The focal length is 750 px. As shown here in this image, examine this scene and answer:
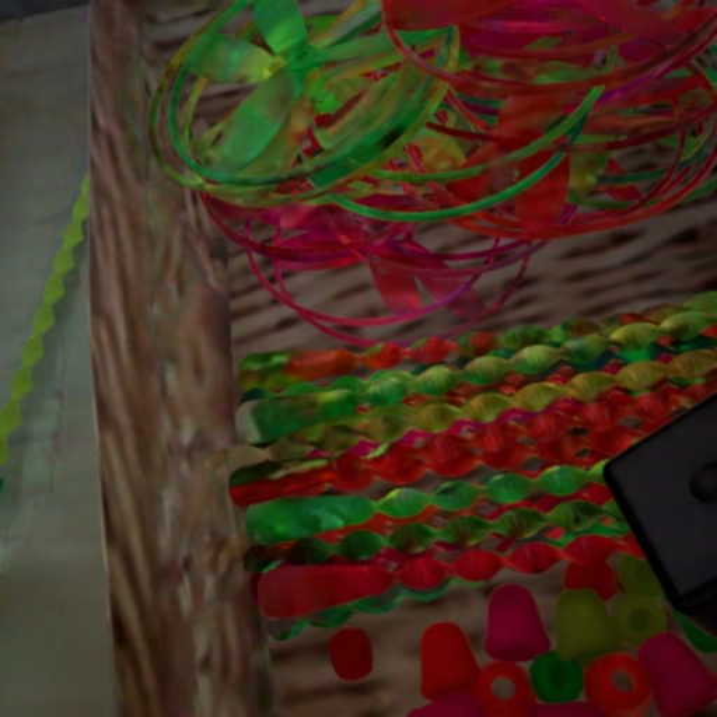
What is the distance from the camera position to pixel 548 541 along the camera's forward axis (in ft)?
0.85

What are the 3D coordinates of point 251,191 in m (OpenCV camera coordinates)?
(-0.043, -0.067, 0.297)

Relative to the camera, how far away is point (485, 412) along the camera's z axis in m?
0.28

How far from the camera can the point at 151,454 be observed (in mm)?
231

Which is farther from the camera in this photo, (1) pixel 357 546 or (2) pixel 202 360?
(2) pixel 202 360

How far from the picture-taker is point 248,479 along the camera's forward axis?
0.28m

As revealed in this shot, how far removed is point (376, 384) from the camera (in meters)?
0.29

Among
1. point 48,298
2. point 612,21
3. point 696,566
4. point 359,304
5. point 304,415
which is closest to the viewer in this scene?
point 696,566

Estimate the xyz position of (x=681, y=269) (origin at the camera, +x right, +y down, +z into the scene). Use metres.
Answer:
(0.145, -0.040, 0.335)

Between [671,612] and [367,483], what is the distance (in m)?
0.12

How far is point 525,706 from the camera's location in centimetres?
24.5

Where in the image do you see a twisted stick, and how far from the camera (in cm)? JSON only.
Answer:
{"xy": [248, 488], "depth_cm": 27.2}

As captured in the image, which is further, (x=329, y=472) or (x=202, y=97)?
(x=202, y=97)

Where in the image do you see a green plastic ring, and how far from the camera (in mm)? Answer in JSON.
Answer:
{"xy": [255, 133], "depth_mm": 296}

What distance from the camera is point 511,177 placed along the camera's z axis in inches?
12.27

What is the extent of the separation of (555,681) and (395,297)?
168 mm

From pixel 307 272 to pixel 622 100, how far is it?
0.16 m

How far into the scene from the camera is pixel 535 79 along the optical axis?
281 mm

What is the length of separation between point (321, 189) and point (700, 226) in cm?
18.4
